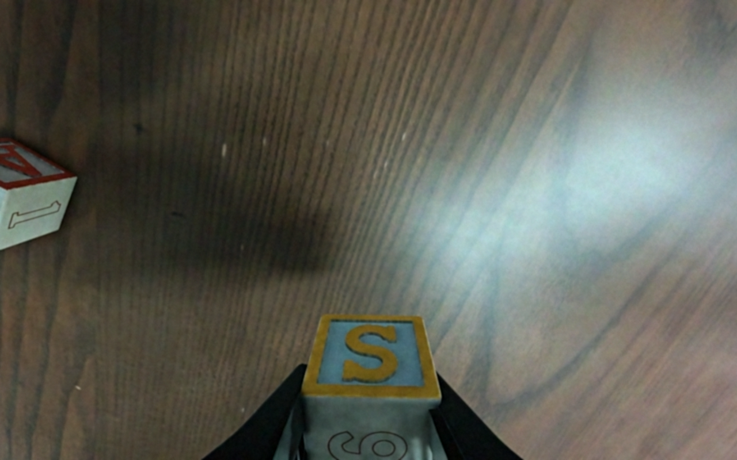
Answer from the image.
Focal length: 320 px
(1) Compute the depth of the surface at x=18, y=171 in camera coordinates.
Options: 0.122 m | 0.259 m | 0.551 m | 0.057 m
Solution: 0.122 m
(2) Would you say the surface at x=180, y=16 is behind the surface at x=587, y=421, depth-wise, from the camera's view?
Options: No | Yes
Solution: No
(3) Tell me if the surface at x=195, y=91 is nearer to the camera than 0.05 m.
Options: No | Yes
Solution: No
(4) Need the camera-distance difference: the surface at x=716, y=357 minus the surface at x=71, y=10.
Options: 0.079 m | 0.046 m
Solution: 0.046 m
(5) what depth is the surface at x=519, y=414 at
Options: 0.272 m | 0.179 m | 0.118 m
Solution: 0.179 m
(6) Using depth, how far is the surface at x=71, y=10 from the surface at x=519, y=414?
Options: 0.143 m | 0.276 m
Solution: 0.276 m
